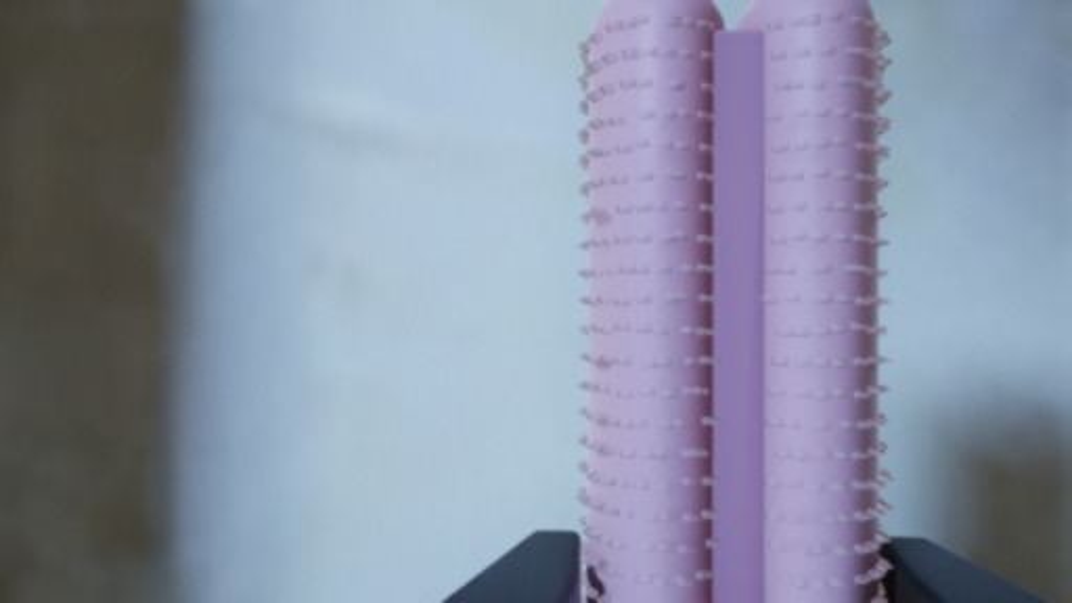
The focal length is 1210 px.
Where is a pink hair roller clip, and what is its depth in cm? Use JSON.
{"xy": [715, 168], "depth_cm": 9.5}
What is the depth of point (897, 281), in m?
0.167
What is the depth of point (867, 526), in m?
0.093
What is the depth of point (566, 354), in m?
0.165
